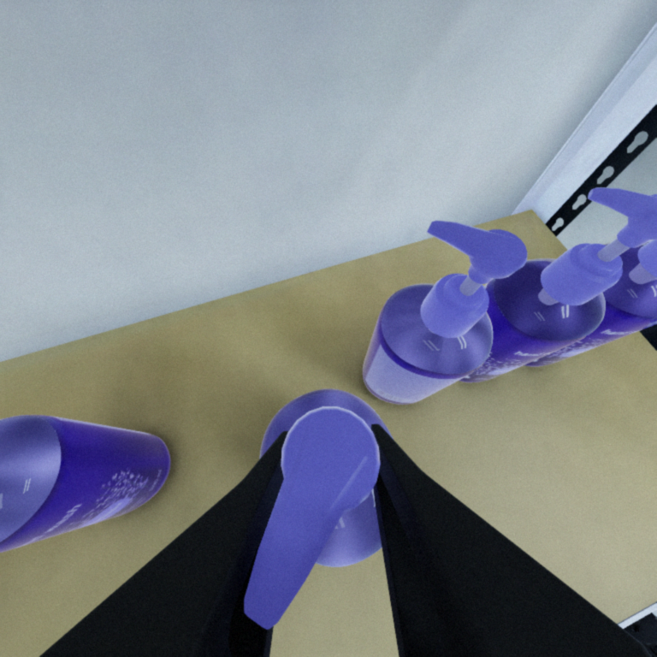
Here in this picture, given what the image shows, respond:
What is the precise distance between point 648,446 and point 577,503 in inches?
3.89

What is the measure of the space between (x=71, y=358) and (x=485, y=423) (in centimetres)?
44.1

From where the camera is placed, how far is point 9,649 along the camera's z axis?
0.698 feet

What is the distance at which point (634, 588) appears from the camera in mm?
230

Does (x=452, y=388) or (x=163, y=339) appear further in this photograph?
(x=163, y=339)

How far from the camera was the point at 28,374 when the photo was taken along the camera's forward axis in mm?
300

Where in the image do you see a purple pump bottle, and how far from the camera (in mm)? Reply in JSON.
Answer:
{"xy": [70, 480], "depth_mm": 155}

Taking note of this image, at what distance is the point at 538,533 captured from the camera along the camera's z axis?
0.803ft

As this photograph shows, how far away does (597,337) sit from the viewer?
0.728ft

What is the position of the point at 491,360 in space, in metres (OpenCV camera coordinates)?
(0.131, 0.026, 0.228)

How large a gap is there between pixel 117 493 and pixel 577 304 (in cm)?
32.3

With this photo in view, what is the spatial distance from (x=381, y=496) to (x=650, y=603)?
323mm

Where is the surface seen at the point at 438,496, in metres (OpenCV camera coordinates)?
(0.024, 0.036, 0.061)

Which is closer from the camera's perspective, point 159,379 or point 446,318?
point 446,318

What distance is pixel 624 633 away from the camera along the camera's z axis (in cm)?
3.4

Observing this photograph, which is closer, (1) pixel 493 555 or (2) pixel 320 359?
(1) pixel 493 555

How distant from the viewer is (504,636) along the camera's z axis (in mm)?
34

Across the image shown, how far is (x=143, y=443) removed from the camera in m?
0.229
